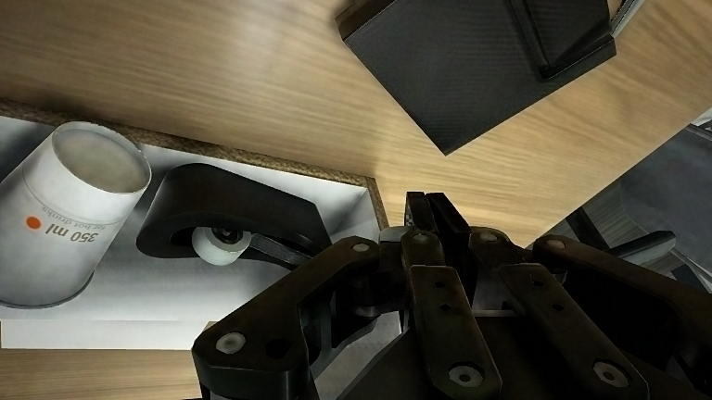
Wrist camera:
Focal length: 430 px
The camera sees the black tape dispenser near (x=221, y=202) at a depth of thirty-one centimetres.
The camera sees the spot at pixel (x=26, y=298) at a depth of twenty-eight centimetres.
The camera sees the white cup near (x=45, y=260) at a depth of twenty-six centimetres.
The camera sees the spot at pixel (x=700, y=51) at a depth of thirty-seven centimetres.
